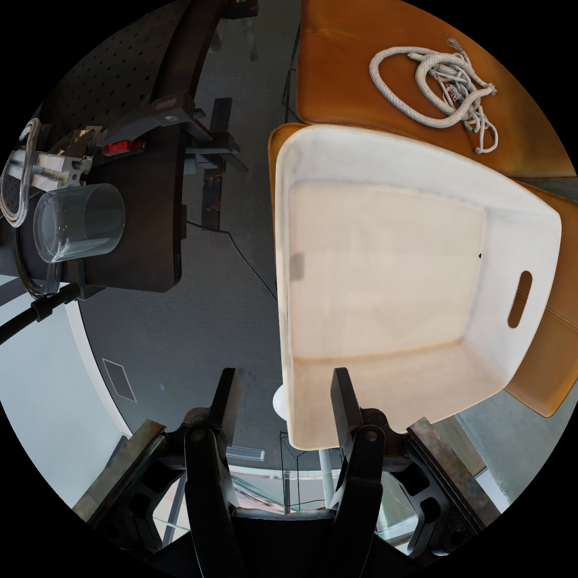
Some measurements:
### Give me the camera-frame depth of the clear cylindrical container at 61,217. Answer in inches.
3.4in

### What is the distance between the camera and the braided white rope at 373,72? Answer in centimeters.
17.7cm

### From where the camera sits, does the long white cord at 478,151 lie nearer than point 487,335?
Yes

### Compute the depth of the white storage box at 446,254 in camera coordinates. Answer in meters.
0.276m

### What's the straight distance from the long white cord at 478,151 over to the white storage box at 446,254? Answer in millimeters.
193mm

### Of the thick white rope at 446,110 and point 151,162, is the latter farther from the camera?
No

